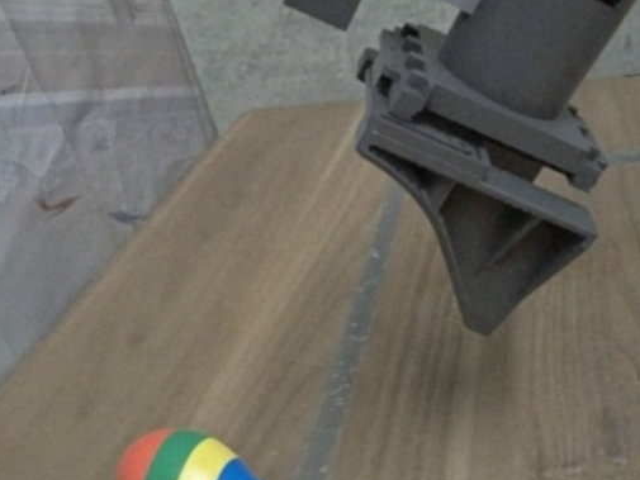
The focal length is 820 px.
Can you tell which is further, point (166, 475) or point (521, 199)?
point (166, 475)

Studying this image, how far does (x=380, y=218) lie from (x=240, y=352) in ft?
0.68

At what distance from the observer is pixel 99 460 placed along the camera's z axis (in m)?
0.51

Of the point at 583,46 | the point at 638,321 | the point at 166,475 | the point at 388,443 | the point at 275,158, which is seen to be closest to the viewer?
the point at 583,46

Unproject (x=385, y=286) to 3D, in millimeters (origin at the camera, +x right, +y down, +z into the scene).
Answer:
(50, 36, 635)

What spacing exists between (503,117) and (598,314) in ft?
0.95

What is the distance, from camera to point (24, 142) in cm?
62.7

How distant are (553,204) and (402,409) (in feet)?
0.72

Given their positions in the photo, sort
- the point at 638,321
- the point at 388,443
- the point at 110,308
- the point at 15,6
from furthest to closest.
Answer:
the point at 110,308, the point at 15,6, the point at 638,321, the point at 388,443

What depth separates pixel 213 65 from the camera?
105.2 cm

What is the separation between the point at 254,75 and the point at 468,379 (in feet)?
2.05

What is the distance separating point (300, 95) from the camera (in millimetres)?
1045

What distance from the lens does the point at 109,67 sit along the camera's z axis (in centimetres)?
76.1

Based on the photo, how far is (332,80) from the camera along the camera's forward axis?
1.02 m

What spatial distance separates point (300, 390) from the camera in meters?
0.54

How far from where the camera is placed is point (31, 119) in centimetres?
63.5

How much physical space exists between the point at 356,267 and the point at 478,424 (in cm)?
20.6

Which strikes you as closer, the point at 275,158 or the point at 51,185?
the point at 51,185

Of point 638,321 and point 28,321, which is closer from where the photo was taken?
point 638,321

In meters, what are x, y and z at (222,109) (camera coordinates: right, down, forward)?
(-0.131, -0.175, 1.082)

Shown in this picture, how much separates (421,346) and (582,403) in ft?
0.37

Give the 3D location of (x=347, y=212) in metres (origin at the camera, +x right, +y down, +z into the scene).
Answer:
(0.025, -0.026, 0.757)

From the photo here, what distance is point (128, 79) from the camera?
2.615 ft
